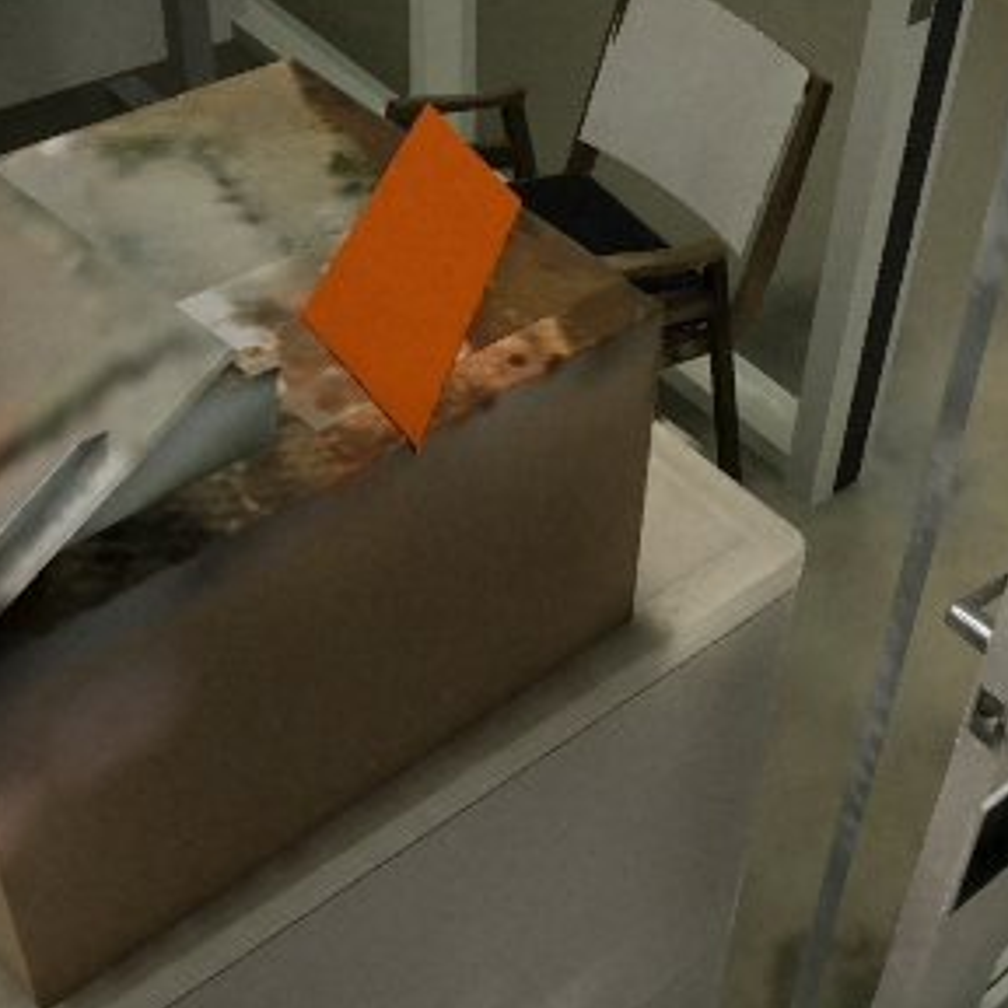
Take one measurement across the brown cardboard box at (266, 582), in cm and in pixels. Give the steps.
Real size: about 29.7 cm
Endpoints: (266, 66), (266, 863)
Apparent size = 863 - 66 = 797 px
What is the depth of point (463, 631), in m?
0.597
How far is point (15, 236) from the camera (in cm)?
48.7
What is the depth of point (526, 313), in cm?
57.3
